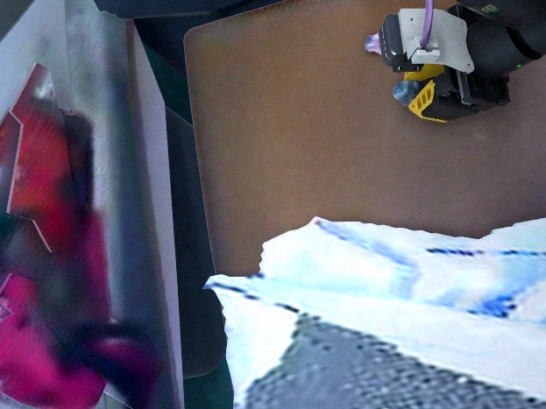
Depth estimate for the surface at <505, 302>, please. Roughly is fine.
Approximately 22 inches.
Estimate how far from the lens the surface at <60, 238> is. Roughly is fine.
Approximately 32 inches.
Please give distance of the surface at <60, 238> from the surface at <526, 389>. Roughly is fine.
Approximately 23 inches.
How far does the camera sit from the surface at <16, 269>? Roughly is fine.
Approximately 32 inches.
